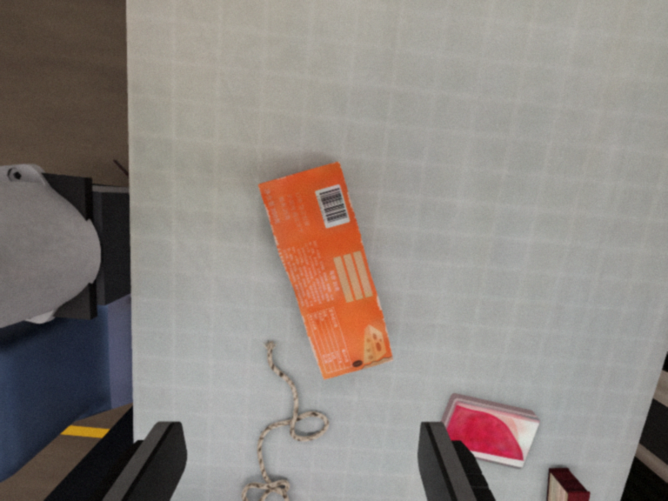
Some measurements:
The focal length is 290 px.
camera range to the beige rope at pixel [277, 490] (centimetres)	39.8
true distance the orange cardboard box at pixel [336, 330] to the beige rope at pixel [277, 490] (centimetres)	26.7
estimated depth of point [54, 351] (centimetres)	43.0
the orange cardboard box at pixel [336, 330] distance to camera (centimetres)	31.6
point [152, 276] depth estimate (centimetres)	35.4
